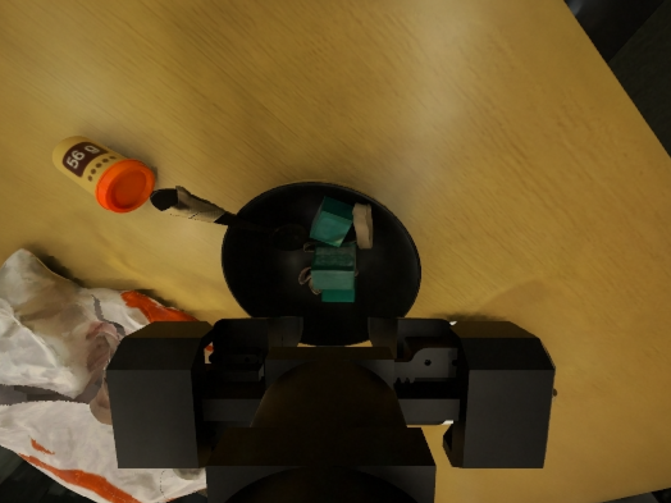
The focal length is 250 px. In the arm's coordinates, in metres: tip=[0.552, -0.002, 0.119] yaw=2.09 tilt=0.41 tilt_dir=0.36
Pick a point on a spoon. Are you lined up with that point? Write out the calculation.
Spoon: pixel (281, 237)
Going straight down, the gripper lands at: (339, 286)
Gap right in the picture ~ -0.059 m
Gap up in the picture ~ 0.037 m
Picture right, in the arm's axes = (cos(yaw), sin(yaw)) = (cos(2.09), sin(2.09)) = (-0.496, 0.868)
Picture up, in the arm's axes = (-sin(yaw), cos(yaw)) = (-0.868, -0.496)
Move = gap right * picture right + gap up * picture up = -0.059 * (-0.496, 0.868) + 0.037 * (-0.868, -0.496) = (-0.003, -0.070) m
Goal = tip + move = (0.552, -0.002) + (-0.003, -0.070) = (0.549, -0.072) m
Distance to move = sqrt((-0.003)**2 + (-0.070)**2) = 0.070 m
Lined up (within 0.02 m)? 0.070 >= 0.02, so no
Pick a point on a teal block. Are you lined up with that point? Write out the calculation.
Teal block: pixel (324, 224)
Going straight down, the gripper lands at: (339, 286)
Gap right in the picture ~ -0.015 m
Gap up in the picture ~ 0.057 m
Picture right, in the arm's axes = (cos(yaw), sin(yaw)) = (cos(2.09), sin(2.09)) = (-0.496, 0.868)
Picture up, in the arm's axes = (-sin(yaw), cos(yaw)) = (-0.868, -0.496)
Move = gap right * picture right + gap up * picture up = -0.015 * (-0.496, 0.868) + 0.057 * (-0.868, -0.496) = (-0.042, -0.041) m
Goal = tip + move = (0.552, -0.002) + (-0.042, -0.041) = (0.510, -0.043) m
Distance to move = sqrt((-0.042)**2 + (-0.041)**2) = 0.059 m
Lined up (within 0.02 m)? 0.059 >= 0.02, so no
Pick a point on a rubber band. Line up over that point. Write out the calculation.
Rubber band: pixel (365, 229)
Going straight down, the gripper lands at: (339, 286)
Gap right in the picture ~ 0.023 m
Gap up in the picture ~ 0.049 m
Picture right, in the arm's axes = (cos(yaw), sin(yaw)) = (cos(2.09), sin(2.09)) = (-0.496, 0.868)
Picture up, in the arm's axes = (-sin(yaw), cos(yaw)) = (-0.868, -0.496)
Move = gap right * picture right + gap up * picture up = 0.023 * (-0.496, 0.868) + 0.049 * (-0.868, -0.496) = (-0.054, -0.004) m
Goal = tip + move = (0.552, -0.002) + (-0.054, -0.004) = (0.498, -0.006) m
Distance to move = sqrt((-0.054)**2 + (-0.004)**2) = 0.054 m
Lined up before the move (within 0.02 m)? 0.054 >= 0.02, so no
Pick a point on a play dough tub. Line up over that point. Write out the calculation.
Play dough tub: pixel (83, 159)
Going straight down, the gripper lands at: (339, 286)
Gap right in the picture ~ -0.210 m
Gap up in the picture ~ 0.112 m
Picture right, in the arm's axes = (cos(yaw), sin(yaw)) = (cos(2.09), sin(2.09)) = (-0.496, 0.868)
Picture up, in the arm's axes = (-sin(yaw), cos(yaw)) = (-0.868, -0.496)
Move = gap right * picture right + gap up * picture up = -0.210 * (-0.496, 0.868) + 0.112 * (-0.868, -0.496) = (0.007, -0.238) m
Goal = tip + move = (0.552, -0.002) + (0.007, -0.238) = (0.559, -0.240) m
Distance to move = sqrt(0.007**2 + (-0.238)**2) = 0.238 m
Lined up before the move (within 0.02 m)? 0.238 >= 0.02, so no
